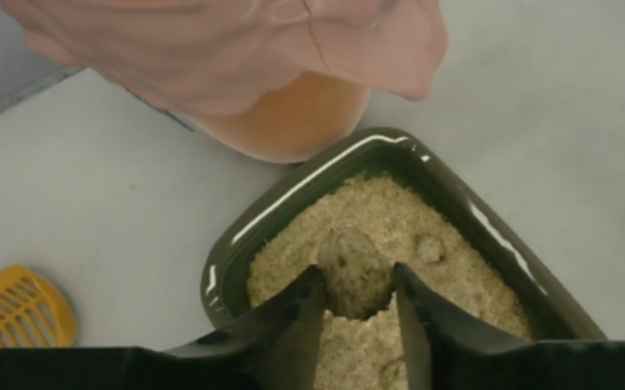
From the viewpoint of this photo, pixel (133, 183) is 15.6 in away.
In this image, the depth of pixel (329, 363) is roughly 11.2 in.
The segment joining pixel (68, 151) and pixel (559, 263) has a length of 23.8 in.
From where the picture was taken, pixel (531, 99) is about 13.4 in away.
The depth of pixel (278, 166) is 14.7 in.
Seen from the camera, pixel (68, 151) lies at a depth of 16.5 in.
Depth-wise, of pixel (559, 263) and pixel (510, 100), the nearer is pixel (559, 263).
